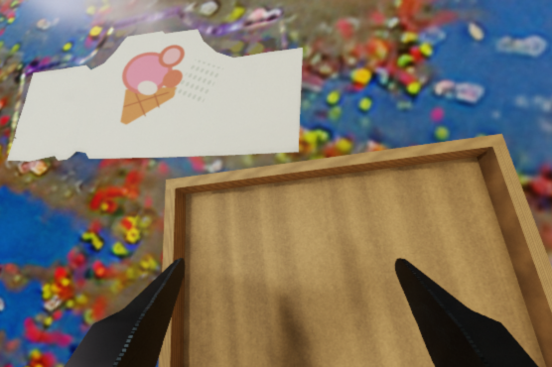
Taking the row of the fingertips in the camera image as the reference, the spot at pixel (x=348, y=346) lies below it.
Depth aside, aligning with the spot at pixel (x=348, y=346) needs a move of 4.2 centimetres right and 8.9 centimetres down.
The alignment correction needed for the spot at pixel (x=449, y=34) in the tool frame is 14.7 centimetres right and 9.1 centimetres up.
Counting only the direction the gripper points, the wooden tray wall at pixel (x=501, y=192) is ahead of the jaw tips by 5.9 centimetres.
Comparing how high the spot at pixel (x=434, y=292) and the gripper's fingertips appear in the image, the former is lower.
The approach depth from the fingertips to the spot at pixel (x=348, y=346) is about 0.9 centimetres.
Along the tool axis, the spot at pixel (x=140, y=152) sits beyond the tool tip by 14.2 centimetres.
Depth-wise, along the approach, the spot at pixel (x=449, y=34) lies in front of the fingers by 17.9 centimetres.
